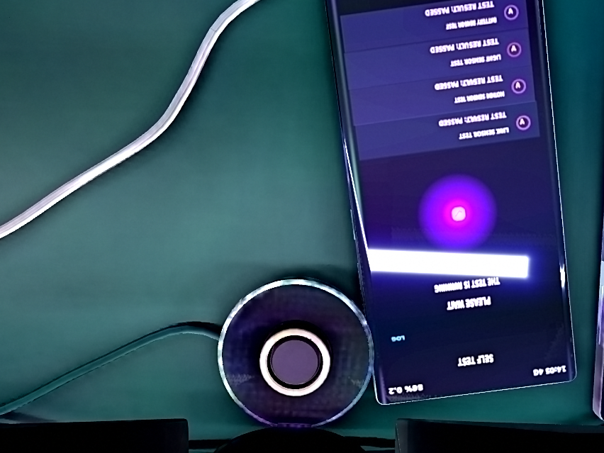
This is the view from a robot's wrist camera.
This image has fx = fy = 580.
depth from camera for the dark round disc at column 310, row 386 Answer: ~19.8 centimeters
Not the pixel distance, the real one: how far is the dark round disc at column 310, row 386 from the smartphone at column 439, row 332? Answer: ~5.0 centimeters
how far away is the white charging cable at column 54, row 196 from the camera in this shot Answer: ~21.1 centimeters
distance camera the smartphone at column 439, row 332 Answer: ~20.6 centimeters
